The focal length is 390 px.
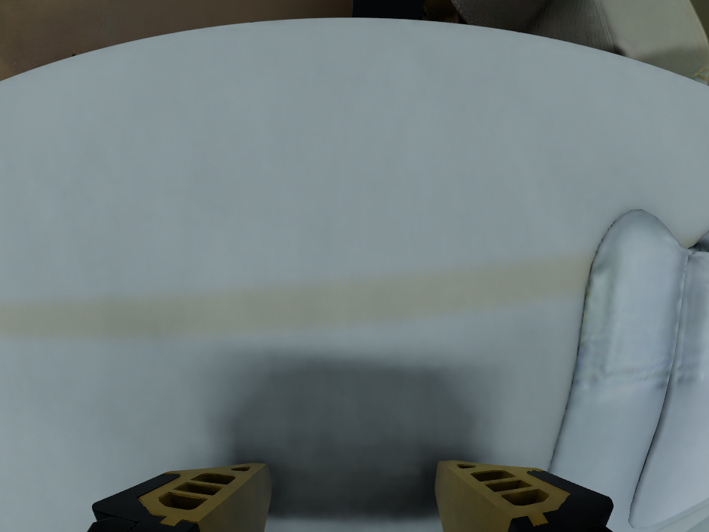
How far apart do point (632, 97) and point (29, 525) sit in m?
0.358

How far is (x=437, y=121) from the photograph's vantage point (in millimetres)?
121

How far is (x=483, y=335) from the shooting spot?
127mm

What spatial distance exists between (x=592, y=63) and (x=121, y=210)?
18.5cm

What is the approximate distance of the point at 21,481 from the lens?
0.413 feet

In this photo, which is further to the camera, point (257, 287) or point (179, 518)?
point (257, 287)

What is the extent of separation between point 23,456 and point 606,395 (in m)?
0.257

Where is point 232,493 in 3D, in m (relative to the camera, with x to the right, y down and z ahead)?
(-0.031, 0.058, 0.086)

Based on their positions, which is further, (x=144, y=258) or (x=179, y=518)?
(x=144, y=258)

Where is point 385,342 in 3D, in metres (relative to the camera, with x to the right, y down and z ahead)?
(0.010, 0.025, 0.126)

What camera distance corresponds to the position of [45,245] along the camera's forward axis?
0.119 meters

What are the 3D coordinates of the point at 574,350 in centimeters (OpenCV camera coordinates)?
(8.2, 3.1, 12.9)

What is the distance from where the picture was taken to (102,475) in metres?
0.126

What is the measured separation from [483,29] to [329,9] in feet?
2.833

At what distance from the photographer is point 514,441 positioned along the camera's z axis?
0.131 metres

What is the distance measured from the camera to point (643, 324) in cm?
12.3

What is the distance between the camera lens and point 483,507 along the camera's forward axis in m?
0.081

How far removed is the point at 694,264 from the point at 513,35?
0.118 m

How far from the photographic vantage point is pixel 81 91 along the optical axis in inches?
4.54

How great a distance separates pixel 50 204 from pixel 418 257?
0.454 feet

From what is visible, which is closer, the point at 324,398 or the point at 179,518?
the point at 179,518
